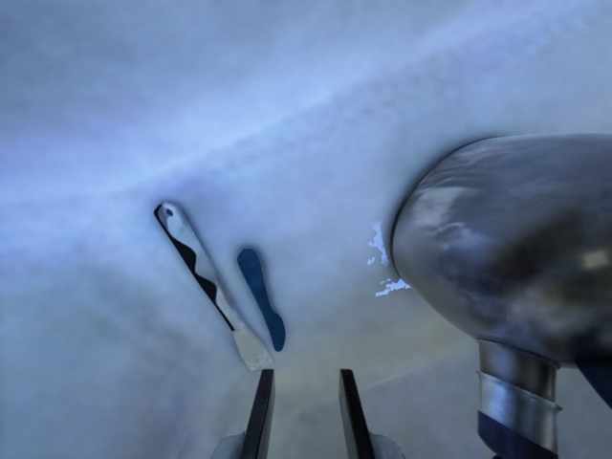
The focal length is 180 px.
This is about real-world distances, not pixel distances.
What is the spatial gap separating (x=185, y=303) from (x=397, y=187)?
0.265m

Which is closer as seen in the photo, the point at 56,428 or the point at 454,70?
the point at 56,428

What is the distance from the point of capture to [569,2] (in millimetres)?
122

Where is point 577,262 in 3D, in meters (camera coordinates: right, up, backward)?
(0.141, -0.017, -0.093)

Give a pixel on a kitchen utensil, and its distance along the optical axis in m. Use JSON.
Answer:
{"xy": [173, 230], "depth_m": 0.165}

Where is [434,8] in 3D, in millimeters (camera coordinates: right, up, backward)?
(52, 89, -72)

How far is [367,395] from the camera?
0.963ft

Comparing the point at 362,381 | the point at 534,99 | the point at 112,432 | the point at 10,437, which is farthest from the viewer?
the point at 362,381

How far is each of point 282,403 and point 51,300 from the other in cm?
33.0

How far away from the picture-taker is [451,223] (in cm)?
13.6

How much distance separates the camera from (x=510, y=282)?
0.109 meters

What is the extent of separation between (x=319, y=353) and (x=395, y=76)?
0.333 metres

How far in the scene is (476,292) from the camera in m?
0.123

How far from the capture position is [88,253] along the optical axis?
0.463 feet

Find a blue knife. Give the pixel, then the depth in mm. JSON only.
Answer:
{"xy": [255, 275], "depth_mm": 194}

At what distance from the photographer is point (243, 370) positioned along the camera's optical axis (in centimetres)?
25.6

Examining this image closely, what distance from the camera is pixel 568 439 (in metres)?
0.214

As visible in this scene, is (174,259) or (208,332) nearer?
(174,259)

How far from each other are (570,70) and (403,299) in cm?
27.9
